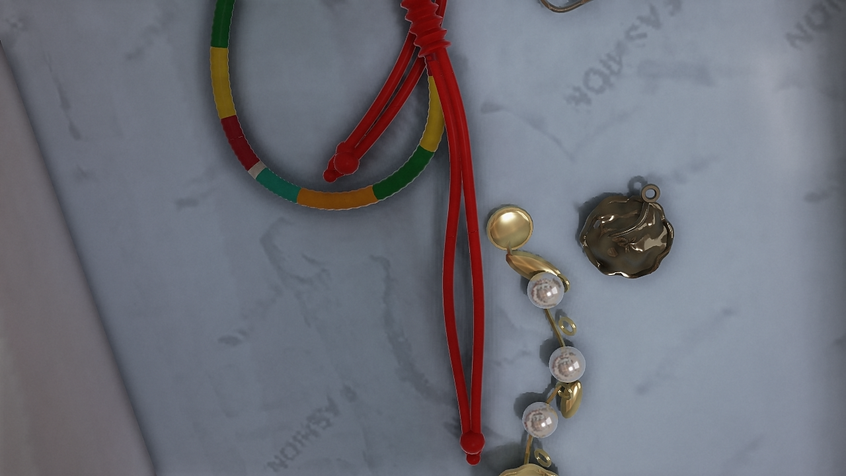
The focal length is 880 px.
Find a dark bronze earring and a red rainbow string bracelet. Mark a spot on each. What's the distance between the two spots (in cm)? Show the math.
Dark bronze earring: pixel (641, 219), depth ≈ 14.5 cm
Red rainbow string bracelet: pixel (348, 164), depth ≈ 14.9 cm
Offset across the image ≈ 5.0 cm
Depth offset = 14.9 - 14.5 = 0.4 cm
Straight-line distance = √(offset across the image² + depth offset²) = √(5.0² + 0.4²) = 5.0 cm
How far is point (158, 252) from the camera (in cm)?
16.2
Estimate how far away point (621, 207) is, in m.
0.148
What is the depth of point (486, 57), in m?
0.147
